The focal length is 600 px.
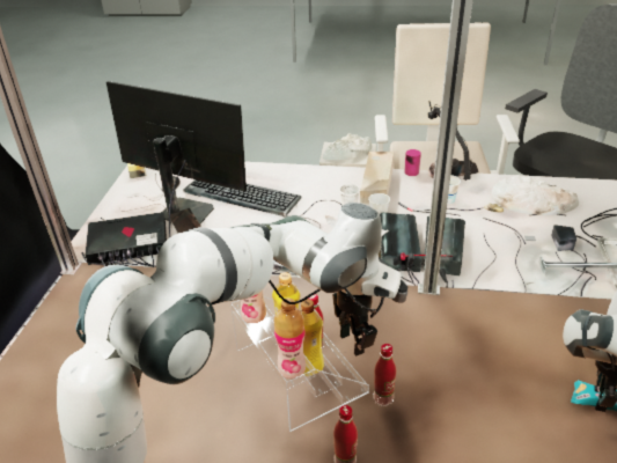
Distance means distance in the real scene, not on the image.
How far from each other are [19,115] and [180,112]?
53.5cm

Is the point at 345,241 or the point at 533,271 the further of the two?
the point at 533,271

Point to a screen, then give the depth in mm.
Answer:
(189, 122), 2024 mm

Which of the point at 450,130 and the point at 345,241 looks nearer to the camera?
the point at 345,241

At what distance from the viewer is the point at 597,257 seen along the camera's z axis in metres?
1.963

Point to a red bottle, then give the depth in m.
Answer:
(347,443), 1.298 m

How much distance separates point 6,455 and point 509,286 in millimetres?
1448

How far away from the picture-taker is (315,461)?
54.39 inches

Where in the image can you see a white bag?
(512, 196)

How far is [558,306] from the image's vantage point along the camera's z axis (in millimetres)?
1775

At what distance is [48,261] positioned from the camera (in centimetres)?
204.3

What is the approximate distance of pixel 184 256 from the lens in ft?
2.669

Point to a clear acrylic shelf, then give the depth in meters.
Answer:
(327,384), 1.424 meters

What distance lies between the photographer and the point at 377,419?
1470mm

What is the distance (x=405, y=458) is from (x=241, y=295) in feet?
2.358

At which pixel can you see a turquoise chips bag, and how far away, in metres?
(584, 394), 1.480 metres

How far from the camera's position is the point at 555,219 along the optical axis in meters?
2.141

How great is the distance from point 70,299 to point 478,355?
1.219 meters

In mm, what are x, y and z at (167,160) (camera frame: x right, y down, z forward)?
(-479, -241, 2037)

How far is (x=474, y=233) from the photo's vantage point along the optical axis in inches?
82.19

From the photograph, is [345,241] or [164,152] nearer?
[345,241]

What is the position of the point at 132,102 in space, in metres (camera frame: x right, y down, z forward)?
(-0.613, -0.450, 2.091)
